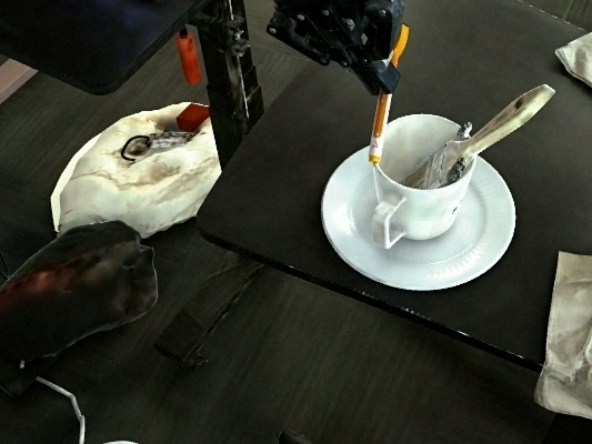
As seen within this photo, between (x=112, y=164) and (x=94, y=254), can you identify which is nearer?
(x=94, y=254)

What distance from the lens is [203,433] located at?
1.39m

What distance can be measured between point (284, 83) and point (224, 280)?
0.62 metres

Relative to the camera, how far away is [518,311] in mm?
706

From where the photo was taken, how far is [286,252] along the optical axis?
76.1 centimetres

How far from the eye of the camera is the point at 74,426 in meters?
1.41

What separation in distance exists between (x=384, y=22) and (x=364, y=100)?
317 mm

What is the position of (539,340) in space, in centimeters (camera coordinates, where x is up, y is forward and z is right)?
(-10.5, 68.8, 21.5)

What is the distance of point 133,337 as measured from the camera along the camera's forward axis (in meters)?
1.51

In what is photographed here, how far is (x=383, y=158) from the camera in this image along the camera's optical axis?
2.449 feet

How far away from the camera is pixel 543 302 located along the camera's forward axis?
710 millimetres

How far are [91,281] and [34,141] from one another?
1.781 ft

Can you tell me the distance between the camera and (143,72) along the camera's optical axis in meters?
1.97

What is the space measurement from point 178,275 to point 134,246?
130 mm

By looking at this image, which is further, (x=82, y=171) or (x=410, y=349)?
(x=82, y=171)

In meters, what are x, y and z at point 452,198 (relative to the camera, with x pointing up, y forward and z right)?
(0.021, 0.698, 0.140)

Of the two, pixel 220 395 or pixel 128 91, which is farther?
pixel 128 91
